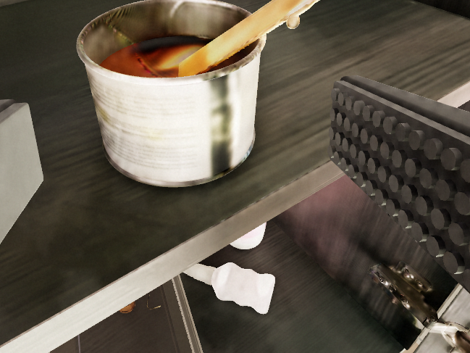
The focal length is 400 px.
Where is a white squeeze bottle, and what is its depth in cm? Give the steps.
Position in the image: (262, 285)
Edges: (212, 277), (271, 295)
Size in pixels = sqrt((271 - 212)**2 + (295 - 277)**2) = 62 px
True size ~ 7.2 cm
Depth = focal length * true size / size in pixels = 400 * 7.2 / 62 = 46.5 cm
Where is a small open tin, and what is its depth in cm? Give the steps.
Position in the image: (155, 126)
Edges: (91, 92), (257, 92)
Size in pixels = 257 - 91 = 166 px
True size ~ 5.9 cm
Depth = focal length * true size / size in pixels = 400 * 5.9 / 166 = 14.2 cm
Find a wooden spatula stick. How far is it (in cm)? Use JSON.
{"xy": [290, 6], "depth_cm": 13.3}
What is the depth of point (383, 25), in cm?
25.1
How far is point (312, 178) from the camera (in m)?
0.159
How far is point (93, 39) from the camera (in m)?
0.153
